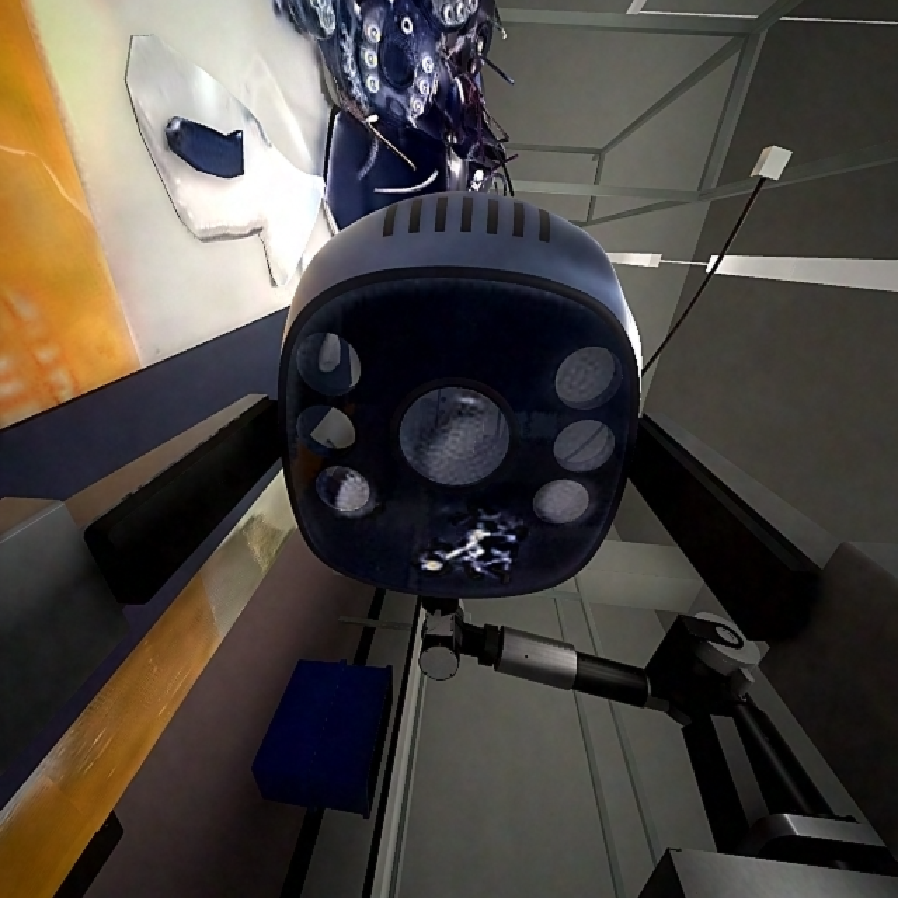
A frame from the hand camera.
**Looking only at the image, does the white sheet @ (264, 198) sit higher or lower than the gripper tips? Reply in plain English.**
The white sheet @ (264, 198) is higher in the image.

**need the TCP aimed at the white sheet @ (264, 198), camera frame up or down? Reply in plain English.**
Up, toward the white sheet @ (264, 198).

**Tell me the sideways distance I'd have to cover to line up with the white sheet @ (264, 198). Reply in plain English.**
Around 112 mm to the left.

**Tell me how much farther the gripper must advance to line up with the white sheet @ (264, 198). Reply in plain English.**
172 mm in the pointing direction.

